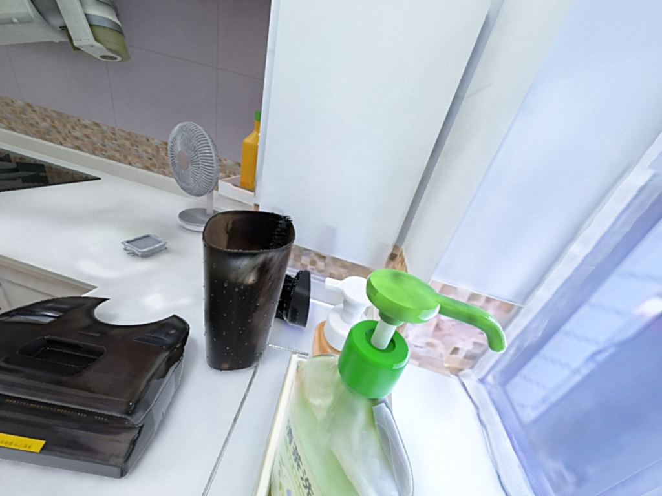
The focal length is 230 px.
Operator: the spot at (x=0, y=321) further than 20 centimeters from cam
Write 1 for yes and 0 for no.
Robot: 1
Operator: What is the distance between the small gray rectangular container at pixel (x=154, y=246) and the spot at (x=41, y=76), measured point to point (centimeters)? Digits only.
Robot: 105.6
Operator: Quick one: depth of the spot at (x=242, y=221) (centimeters)? Digits only.
Robot: 37.9
Operator: the depth at the spot at (x=379, y=272) (centimeters)? Digits only.
Robot: 11.1
